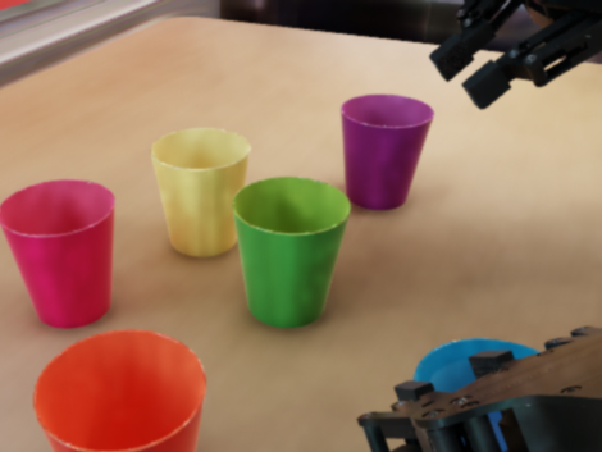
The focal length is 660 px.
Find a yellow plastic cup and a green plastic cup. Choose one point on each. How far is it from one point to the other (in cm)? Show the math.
Yellow plastic cup: at (201, 156), depth ≈ 53.2 cm
Green plastic cup: at (286, 273), depth ≈ 40.7 cm
Offset across the image ≈ 10.5 cm
Depth offset = 53.2 − 40.7 = 12.5 cm
Total distance = √(offset across the image² + depth offset²) = √(10.5² + 12.5²) = 16.3 cm
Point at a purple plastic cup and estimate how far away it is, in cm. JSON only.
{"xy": [368, 138], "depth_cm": 52.6}
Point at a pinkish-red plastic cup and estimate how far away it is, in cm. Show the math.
Pixel: (73, 270)
Edges: (56, 180), (56, 327)
Span in the image = 327 − 180 = 147 px
True span ≈ 10.0 cm
Depth = focal length × true span ÷ span in the image = 660 × 10.0 ÷ 147 = 44.9 cm
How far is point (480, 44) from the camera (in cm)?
35.9
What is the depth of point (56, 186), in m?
0.455
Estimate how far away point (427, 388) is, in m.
0.233
